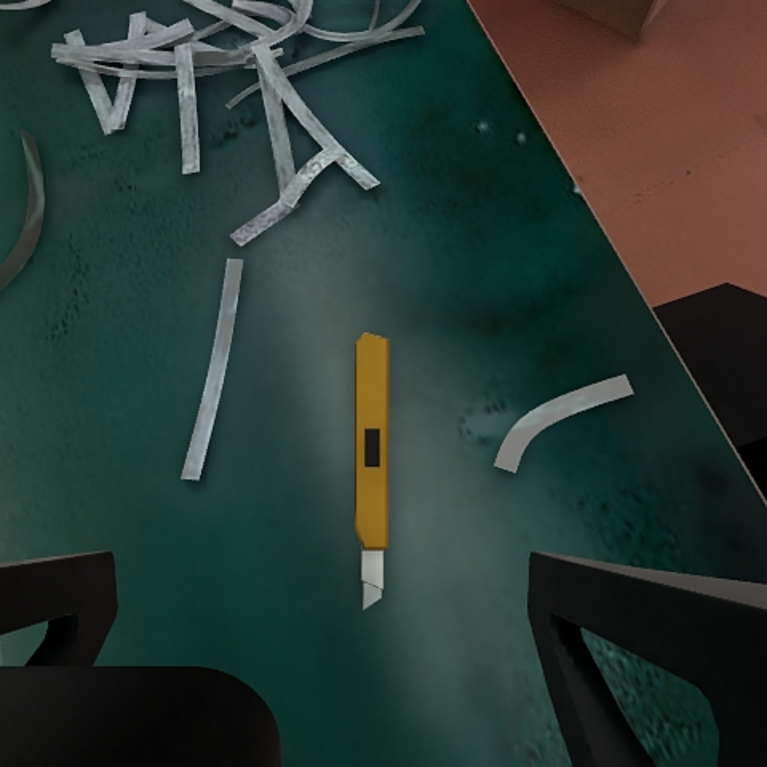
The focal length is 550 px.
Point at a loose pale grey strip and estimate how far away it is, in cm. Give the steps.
Pixel: (202, 440)
Opposite edges: (191, 479), (238, 259)
Size in pixels = sqrt((238 - 191)^2 + (479 - 259)^2) = 225 px
Real size: about 11.7 cm
Distance = focal length * real size / size in pixels = 550 * 11.7 / 225 = 28.6 cm
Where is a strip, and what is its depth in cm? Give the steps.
Pixel: (269, 213)
Opposite edges: (235, 241), (287, 204)
Size in pixels = sqrt((287 - 235)^2 + (241 - 204)^2) = 64 px
Real size: about 3.6 cm
Distance = focal length * real size / size in pixels = 550 * 3.6 / 64 = 30.9 cm
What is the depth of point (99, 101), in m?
0.34
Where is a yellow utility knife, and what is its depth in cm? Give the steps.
Pixel: (369, 470)
Opposite edges: (371, 334), (371, 603)
Size in pixels = 603 - 334 = 269 px
Real size: about 12.5 cm
Distance = focal length * real size / size in pixels = 550 * 12.5 / 269 = 25.6 cm
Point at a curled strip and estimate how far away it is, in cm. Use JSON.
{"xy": [34, 160], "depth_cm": 32.2}
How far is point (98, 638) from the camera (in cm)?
10.9
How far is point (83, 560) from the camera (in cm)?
10.3
